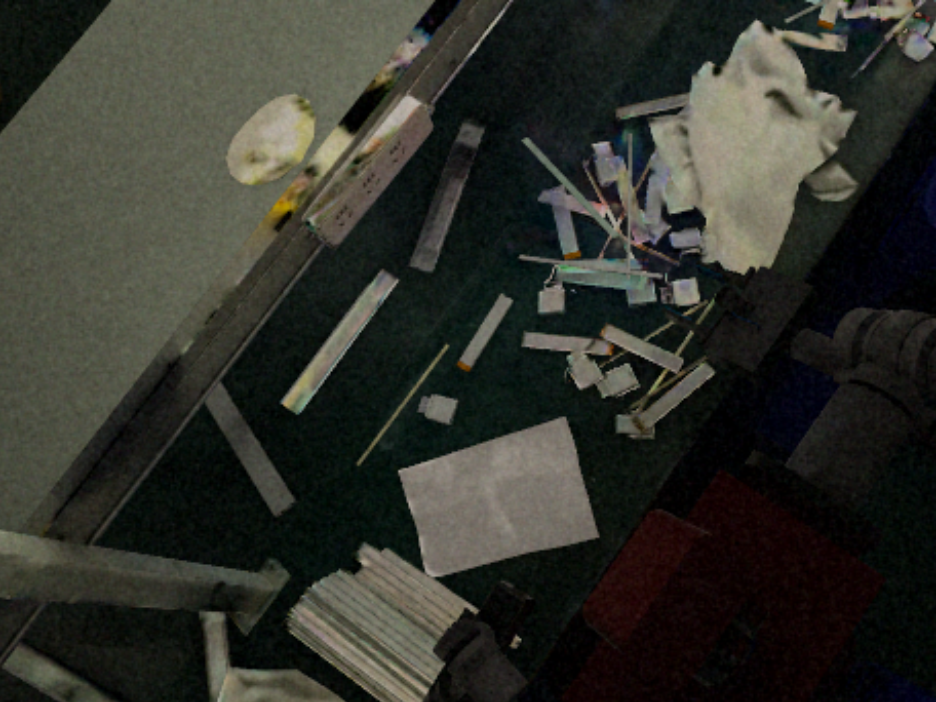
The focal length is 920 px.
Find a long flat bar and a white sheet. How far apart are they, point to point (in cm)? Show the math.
Long flat bar: at (319, 374), depth ≈ 149.9 cm
White sheet: at (497, 505), depth ≈ 139.9 cm
Offset in the image plane ≈ 35.7 cm
Depth offset = 149.9 - 139.9 = 10.0 cm
Distance = sqrt(offset in the image plane^2 + depth offset^2) = sqrt(35.7^2 + 10.0^2) = 37.1 cm
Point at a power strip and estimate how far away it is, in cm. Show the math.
Location: (411, 130)
Opposite edges: (317, 237), (427, 102)
Size in pixels = sqrt((427 - 317)^2 + (237 - 102)^2) = 174 px
Physical size ≈ 19.5 cm
Depth = focal length * physical size / size in pixels = 920 * 19.5 / 174 = 103.1 cm
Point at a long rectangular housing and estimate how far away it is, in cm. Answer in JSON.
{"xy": [427, 579], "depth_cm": 134.9}
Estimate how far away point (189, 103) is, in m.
1.048
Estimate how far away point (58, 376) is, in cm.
98.4
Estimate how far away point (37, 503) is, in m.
0.949
